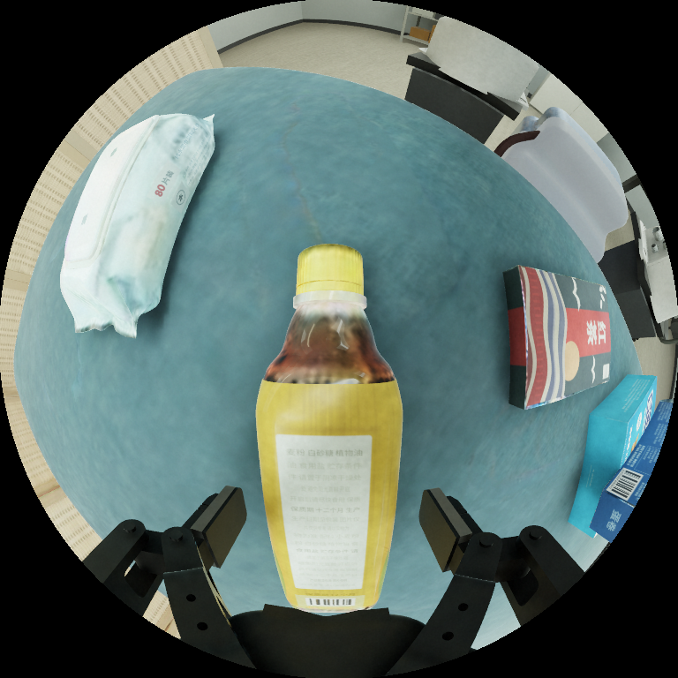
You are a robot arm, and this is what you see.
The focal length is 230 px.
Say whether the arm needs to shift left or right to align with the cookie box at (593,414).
right
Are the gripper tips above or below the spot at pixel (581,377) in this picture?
below
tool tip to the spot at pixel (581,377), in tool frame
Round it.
right: 20 cm, up: 5 cm and forward: 2 cm
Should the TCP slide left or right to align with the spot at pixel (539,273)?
right
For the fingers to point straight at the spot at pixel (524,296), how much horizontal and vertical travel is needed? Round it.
right: 12 cm and up: 11 cm
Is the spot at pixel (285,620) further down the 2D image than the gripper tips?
yes
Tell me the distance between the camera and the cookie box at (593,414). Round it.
~12 cm
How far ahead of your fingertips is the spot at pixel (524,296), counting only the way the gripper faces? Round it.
~2 cm
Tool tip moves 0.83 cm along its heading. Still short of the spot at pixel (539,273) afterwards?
yes
